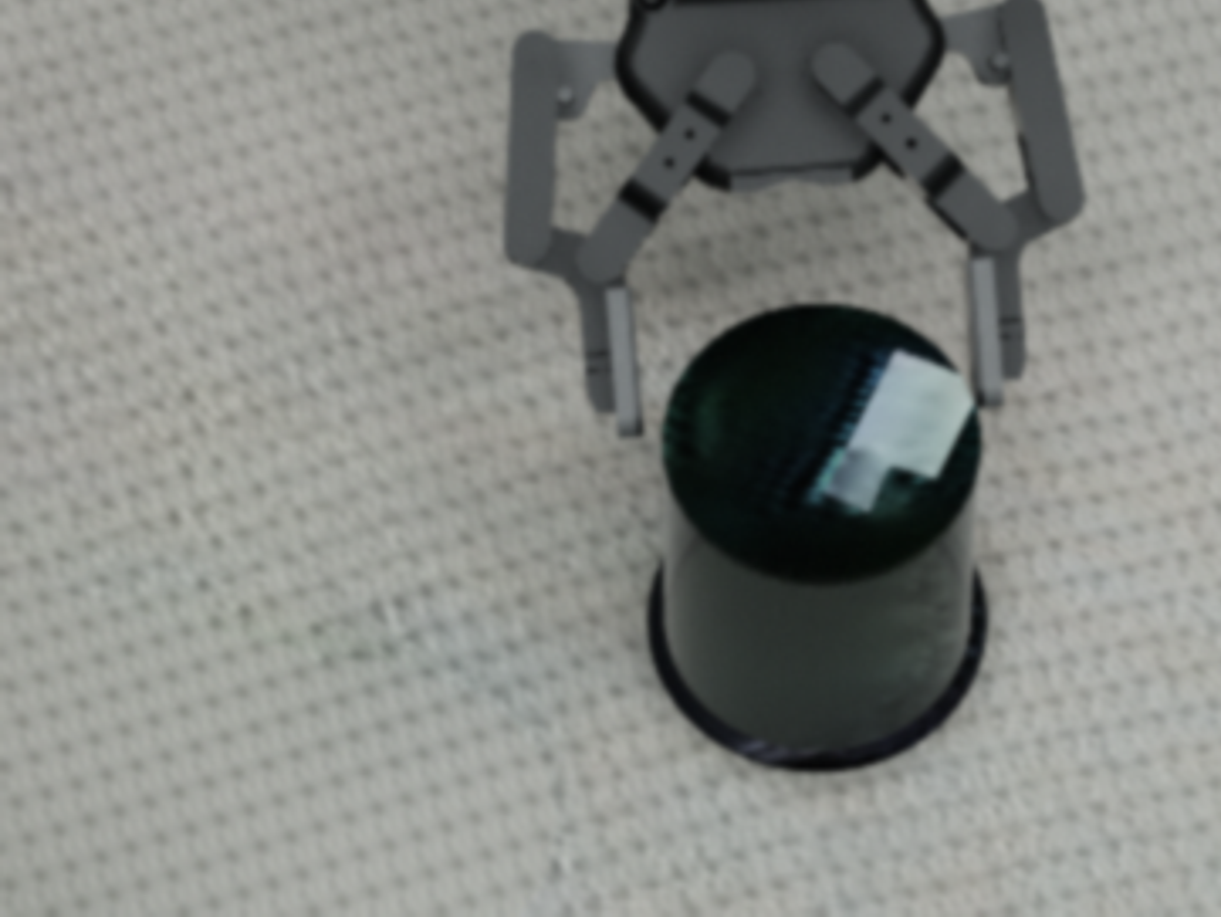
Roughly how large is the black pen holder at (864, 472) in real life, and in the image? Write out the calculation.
True size ~ 12.8 cm
Opposite edges: (816, 305), (816, 771)
Size in pixels = 771 - 305 = 466 px
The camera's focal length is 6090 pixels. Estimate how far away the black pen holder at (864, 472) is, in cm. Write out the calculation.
Distance from the camera = focal length * true size / size in pixels = 6090 * 12.8 / 466 = 167.3 cm
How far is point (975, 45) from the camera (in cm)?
155.7
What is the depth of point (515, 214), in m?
1.54
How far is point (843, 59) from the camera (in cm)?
154.1
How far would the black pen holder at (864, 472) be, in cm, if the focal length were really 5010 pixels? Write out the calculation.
Distance from the camera = focal length * true size / size in pixels = 5010 * 12.8 / 466 = 137.6 cm
